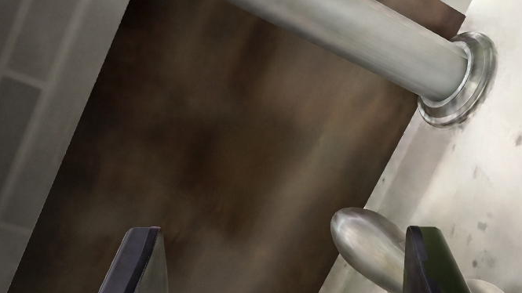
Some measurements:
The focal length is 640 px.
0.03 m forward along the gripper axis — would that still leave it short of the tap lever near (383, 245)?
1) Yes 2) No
1
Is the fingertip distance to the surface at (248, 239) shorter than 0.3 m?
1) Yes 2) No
1
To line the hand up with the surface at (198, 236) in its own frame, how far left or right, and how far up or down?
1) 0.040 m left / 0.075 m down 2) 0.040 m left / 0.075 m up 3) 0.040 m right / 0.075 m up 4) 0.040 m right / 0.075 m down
1
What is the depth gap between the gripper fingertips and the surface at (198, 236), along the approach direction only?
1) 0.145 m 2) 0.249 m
1
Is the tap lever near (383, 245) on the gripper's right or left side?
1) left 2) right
2
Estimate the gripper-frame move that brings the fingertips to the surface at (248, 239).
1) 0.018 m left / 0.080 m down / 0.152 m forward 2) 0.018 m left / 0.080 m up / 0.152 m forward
1
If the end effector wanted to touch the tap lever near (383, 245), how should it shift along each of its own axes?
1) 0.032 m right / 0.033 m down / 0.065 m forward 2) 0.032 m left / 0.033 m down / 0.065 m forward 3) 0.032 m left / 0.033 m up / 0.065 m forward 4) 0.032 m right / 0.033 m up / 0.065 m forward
1
